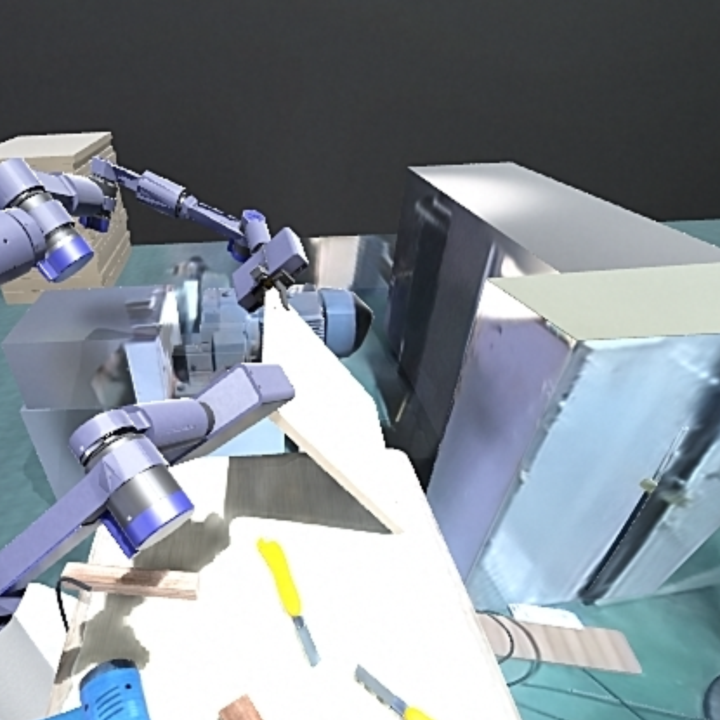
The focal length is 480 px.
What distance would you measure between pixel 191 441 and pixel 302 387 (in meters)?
0.338

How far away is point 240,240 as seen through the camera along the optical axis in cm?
107.7

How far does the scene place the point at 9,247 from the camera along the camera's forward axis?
1.982 feet

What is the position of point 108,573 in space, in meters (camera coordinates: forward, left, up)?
(0.600, 0.383, -0.320)

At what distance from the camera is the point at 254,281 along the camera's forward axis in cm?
93.7

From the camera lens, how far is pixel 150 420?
0.357 meters

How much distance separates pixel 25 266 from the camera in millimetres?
638

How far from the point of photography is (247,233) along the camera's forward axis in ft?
3.382

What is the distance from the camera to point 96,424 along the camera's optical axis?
12.13 inches

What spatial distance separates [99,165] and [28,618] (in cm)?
114.1

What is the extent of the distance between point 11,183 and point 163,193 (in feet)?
1.284

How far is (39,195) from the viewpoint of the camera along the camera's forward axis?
68.5cm

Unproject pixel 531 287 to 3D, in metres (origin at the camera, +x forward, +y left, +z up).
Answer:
(1.409, -0.380, 0.151)
